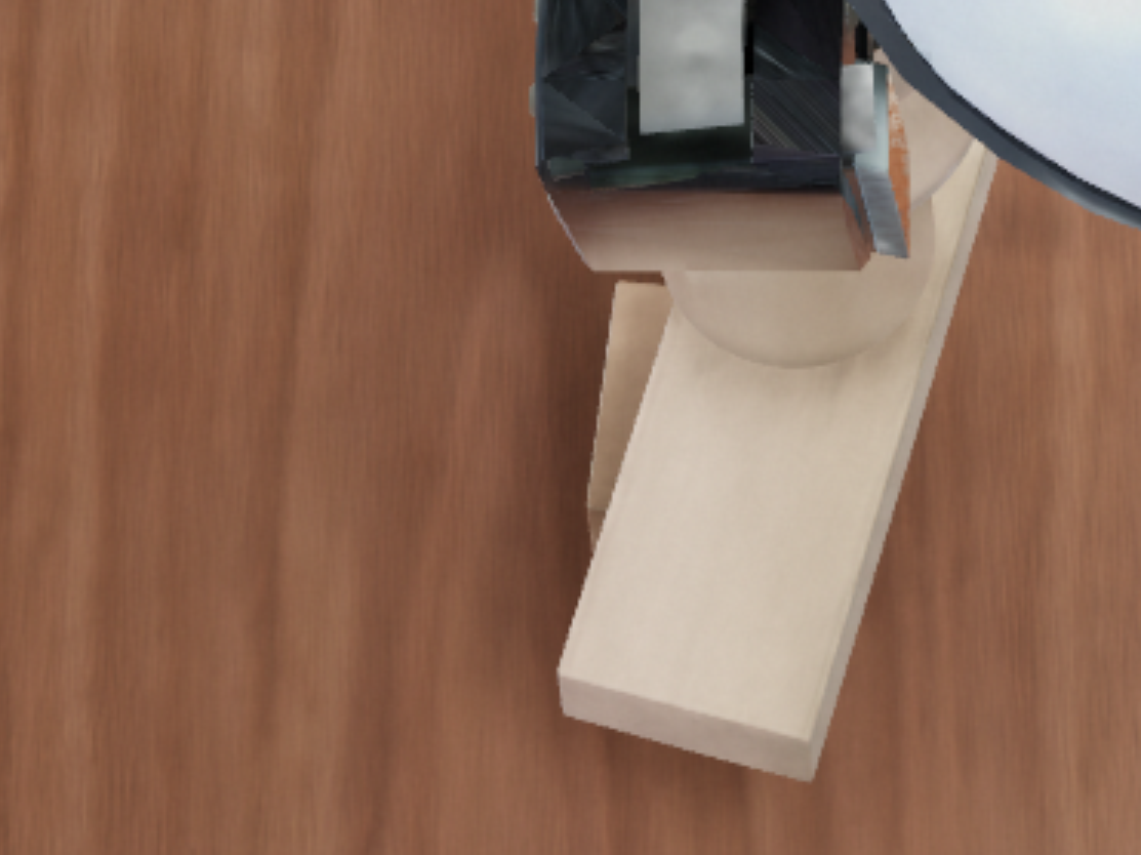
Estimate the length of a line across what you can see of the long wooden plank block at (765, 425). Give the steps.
Actual span ≈ 3.1 cm
Opposite edges: (645, 389), (906, 468)
Apparent span = √((906 - 645)² + (468 - 389)²) = 273 px
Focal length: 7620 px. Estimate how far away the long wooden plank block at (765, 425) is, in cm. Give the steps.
Distance = focal length · actual span / apparent span = 7620 · 3.1 / 273 = 86.5 cm
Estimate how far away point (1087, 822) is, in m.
0.879
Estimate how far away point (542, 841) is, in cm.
88.1
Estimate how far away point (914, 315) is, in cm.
85.8
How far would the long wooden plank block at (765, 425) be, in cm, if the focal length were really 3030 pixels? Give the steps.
Distance = focal length · actual span / apparent span = 3030 · 3.1 / 273 = 34.4 cm
